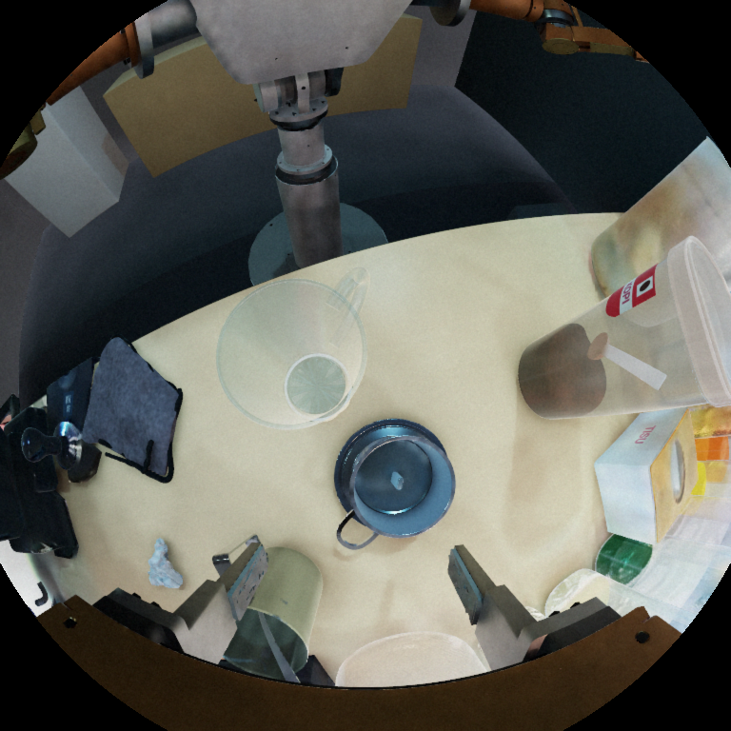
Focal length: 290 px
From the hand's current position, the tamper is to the left.
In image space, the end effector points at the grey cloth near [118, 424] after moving up.
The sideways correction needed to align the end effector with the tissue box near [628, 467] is 26.1 cm to the right.
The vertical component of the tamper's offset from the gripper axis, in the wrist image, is 0.3 cm up.
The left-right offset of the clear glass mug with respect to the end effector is 5.6 cm to the left.
